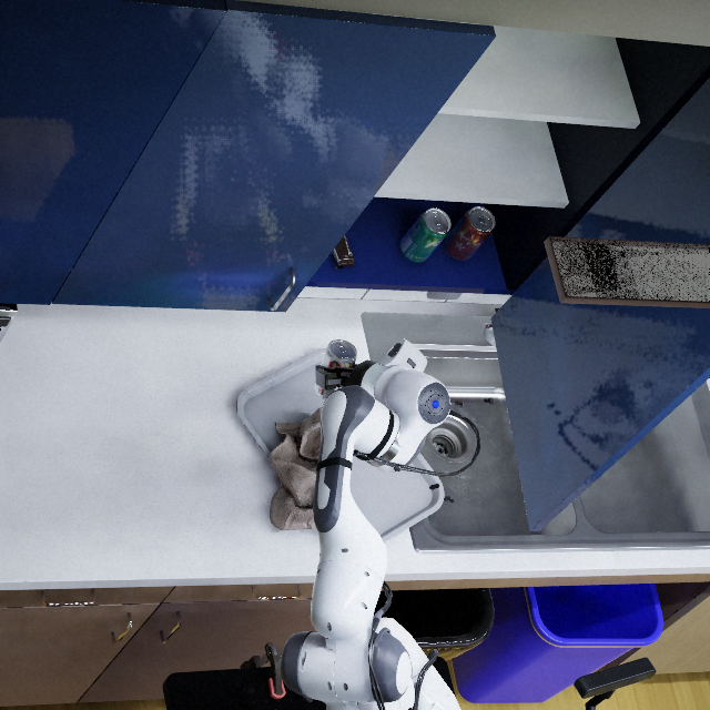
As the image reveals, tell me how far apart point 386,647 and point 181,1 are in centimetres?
113.0

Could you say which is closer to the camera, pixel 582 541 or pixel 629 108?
pixel 629 108

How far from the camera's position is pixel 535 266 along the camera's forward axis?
162.65 inches

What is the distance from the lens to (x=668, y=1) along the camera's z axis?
11.306ft

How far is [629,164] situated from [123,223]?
0.86 metres

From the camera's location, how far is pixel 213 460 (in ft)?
14.86

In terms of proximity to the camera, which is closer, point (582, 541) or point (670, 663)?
point (582, 541)

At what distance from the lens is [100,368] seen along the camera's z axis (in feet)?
14.85

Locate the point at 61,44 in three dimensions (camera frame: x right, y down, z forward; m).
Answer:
(-0.409, -0.432, 3.205)

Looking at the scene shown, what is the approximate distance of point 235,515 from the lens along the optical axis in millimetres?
4489

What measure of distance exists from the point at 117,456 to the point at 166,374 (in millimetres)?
227

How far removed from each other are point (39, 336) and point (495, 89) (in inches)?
48.22

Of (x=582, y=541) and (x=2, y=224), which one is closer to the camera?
(x=2, y=224)

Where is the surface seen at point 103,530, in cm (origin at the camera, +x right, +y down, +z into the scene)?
(-47.5, 33.3, 435.2)

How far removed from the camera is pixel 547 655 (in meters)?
5.23

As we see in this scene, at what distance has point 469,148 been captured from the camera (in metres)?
3.97

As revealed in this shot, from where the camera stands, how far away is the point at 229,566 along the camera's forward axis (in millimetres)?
4426
